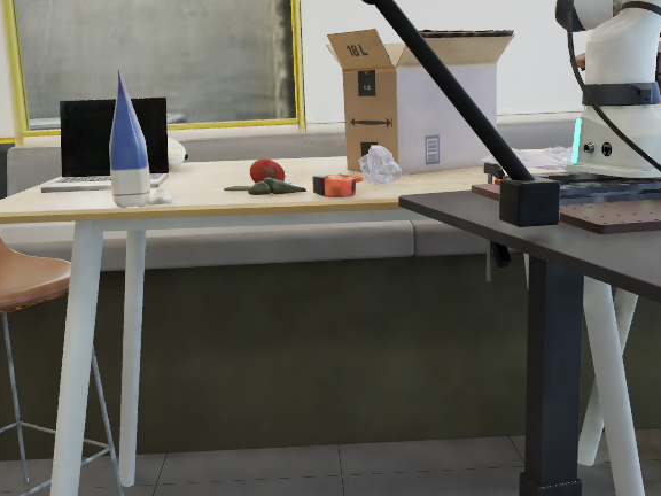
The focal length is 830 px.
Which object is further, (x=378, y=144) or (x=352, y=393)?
(x=352, y=393)

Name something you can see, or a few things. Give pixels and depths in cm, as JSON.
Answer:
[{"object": "plush toy", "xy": [266, 184], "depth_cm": 179.4}]

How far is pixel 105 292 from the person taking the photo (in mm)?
2799

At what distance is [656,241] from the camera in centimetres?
106.3

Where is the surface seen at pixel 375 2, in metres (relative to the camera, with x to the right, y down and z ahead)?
(0.060, -0.326, 1.103)

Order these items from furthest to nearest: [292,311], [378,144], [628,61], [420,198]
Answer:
[292,311], [378,144], [420,198], [628,61]

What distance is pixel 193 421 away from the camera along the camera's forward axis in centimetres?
290.8

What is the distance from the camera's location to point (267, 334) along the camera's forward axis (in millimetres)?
2855

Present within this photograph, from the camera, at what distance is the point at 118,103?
5.362ft

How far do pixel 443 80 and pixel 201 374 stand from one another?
1.991m

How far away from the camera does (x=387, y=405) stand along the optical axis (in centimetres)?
292.7

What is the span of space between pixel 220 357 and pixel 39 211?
1.294 metres

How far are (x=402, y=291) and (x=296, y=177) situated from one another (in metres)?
0.895

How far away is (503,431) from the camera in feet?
9.728

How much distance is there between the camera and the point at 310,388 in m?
2.901

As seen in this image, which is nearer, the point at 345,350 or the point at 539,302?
the point at 539,302

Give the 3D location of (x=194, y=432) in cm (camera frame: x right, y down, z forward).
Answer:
(-48.2, 65.2, 291.6)

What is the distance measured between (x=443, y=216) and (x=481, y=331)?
1623 millimetres
